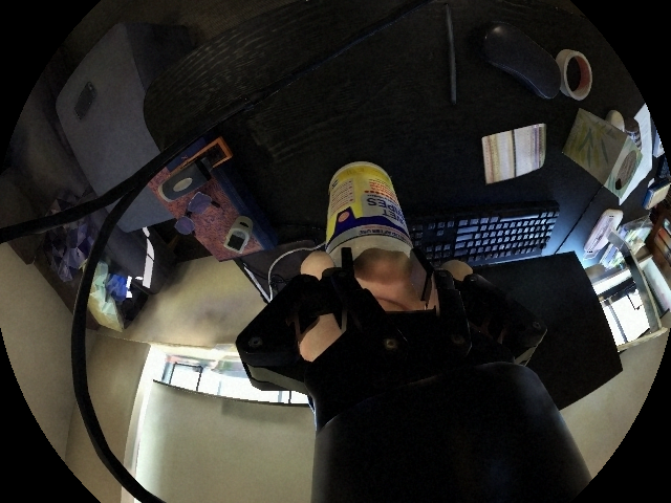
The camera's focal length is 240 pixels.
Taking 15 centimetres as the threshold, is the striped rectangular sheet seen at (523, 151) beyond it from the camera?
yes
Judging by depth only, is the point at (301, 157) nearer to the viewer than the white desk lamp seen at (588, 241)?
yes
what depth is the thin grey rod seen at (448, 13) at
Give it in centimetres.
about 17 centimetres
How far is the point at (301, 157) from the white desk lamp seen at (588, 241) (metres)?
about 0.88 metres
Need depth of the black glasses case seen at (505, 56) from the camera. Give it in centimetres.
about 18 centimetres
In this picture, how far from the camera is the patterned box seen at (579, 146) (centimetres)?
about 24 centimetres
